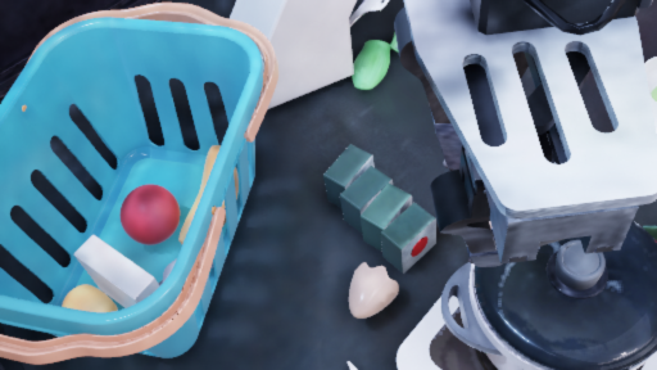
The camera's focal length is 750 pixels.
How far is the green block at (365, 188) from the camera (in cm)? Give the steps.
Physical size ≈ 4.8 cm
Opposite edges: (345, 220), (378, 170)
Size in pixels = √((378 - 345)² + (220 - 170)²) = 60 px
Distance = focal length · physical size / size in pixels = 750 · 4.8 / 60 = 60.0 cm
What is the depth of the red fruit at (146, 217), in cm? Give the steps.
Physical size ≈ 4.6 cm
Opposite edges: (128, 236), (171, 192)
Size in pixels = √((171 - 128)² + (236 - 192)²) = 62 px
Distance = focal length · physical size / size in pixels = 750 · 4.6 / 62 = 55.6 cm
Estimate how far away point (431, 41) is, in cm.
22.4
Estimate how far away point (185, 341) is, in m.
0.521
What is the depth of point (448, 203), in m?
0.241
